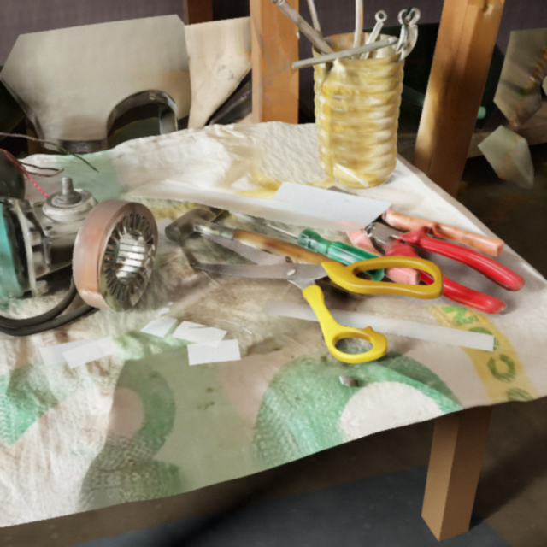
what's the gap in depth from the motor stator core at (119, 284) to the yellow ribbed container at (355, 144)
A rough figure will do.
7 inches.

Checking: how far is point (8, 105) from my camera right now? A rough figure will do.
45 inches.

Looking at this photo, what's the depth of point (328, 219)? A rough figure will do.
30 inches.

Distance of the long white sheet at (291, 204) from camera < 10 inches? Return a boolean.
False

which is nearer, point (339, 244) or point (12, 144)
Point (339, 244).

